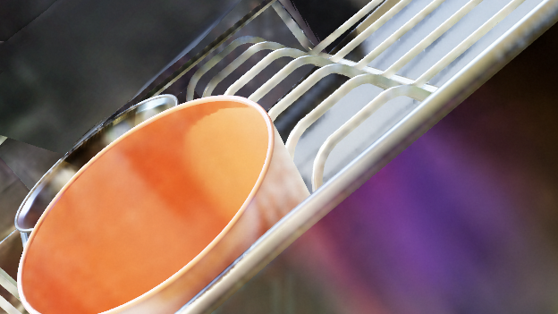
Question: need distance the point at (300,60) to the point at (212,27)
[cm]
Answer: 6.5

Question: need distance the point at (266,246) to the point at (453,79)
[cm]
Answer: 5.6

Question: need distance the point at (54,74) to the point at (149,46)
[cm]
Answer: 5.1

